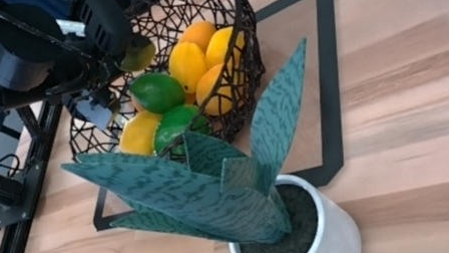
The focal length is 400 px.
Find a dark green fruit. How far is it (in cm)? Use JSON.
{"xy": [152, 99], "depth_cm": 50.6}
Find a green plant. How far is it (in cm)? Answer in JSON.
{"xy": [289, 216], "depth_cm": 34.0}
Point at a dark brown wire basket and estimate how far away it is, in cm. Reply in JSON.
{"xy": [240, 27], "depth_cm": 41.5}
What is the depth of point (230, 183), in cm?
21.7
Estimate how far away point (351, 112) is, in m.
0.43
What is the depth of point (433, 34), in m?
0.40
